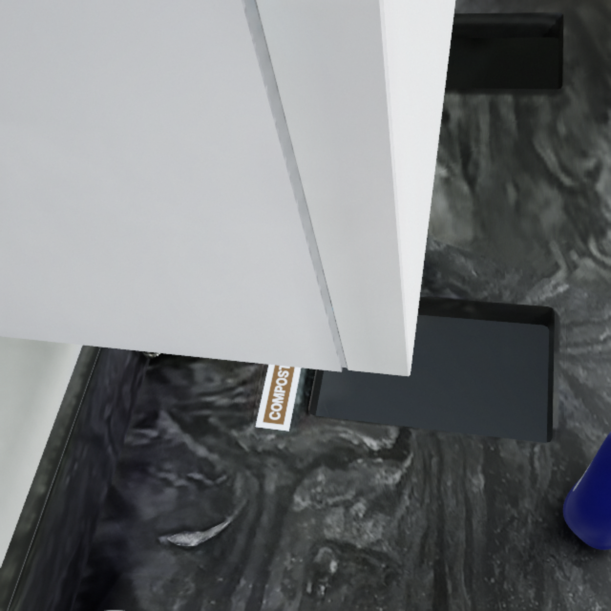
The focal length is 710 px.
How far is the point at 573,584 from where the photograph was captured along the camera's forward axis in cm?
58.9

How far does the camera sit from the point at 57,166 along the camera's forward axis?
0.148 meters

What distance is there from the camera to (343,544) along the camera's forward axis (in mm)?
634

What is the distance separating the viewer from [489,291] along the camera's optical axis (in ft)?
2.418

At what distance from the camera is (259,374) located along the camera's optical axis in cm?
73.1

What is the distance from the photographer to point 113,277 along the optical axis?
0.617 feet

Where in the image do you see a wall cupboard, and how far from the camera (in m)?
[387,144], 0.125 m

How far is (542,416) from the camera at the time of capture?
1.195 meters

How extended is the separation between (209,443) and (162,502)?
7.1 cm

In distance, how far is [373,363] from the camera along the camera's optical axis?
0.206 m

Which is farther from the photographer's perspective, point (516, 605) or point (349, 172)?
point (516, 605)

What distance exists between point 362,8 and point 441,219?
2.321 feet

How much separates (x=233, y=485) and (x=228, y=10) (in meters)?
0.613

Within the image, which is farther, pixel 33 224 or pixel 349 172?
pixel 33 224

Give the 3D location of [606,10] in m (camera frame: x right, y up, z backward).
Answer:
(0.388, 0.379, -0.912)

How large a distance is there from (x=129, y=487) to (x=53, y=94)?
0.616 meters

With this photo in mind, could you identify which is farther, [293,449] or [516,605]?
[293,449]

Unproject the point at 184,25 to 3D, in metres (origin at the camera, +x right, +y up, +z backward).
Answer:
(-0.019, 0.043, -0.109)
